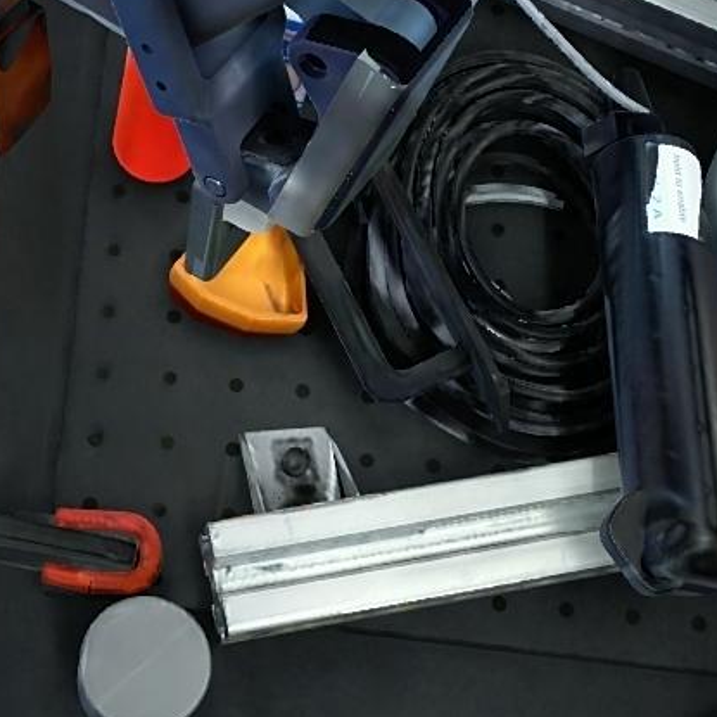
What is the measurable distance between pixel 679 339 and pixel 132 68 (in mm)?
212

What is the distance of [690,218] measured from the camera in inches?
20.45

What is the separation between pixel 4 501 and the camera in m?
0.53

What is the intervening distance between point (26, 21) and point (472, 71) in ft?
0.94

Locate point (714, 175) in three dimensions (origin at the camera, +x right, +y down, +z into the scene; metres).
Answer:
(0.133, -0.069, 0.541)

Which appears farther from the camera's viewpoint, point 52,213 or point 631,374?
point 52,213

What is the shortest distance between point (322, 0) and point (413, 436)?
31.5 centimetres

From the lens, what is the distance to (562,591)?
0.54 m

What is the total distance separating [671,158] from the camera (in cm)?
53.0

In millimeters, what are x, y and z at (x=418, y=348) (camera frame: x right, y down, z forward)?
(23, -4, 548)

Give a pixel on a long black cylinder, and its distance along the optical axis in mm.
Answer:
[664, 522], 470 mm

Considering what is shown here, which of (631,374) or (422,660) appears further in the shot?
(422,660)

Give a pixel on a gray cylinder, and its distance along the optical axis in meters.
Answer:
(139,681), 0.456 meters

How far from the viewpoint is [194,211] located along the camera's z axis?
314 mm

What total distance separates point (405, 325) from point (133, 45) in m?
0.29

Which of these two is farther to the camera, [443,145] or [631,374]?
[443,145]

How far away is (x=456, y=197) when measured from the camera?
556 millimetres

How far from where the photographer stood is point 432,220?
1.834 ft

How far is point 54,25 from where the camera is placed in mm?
590
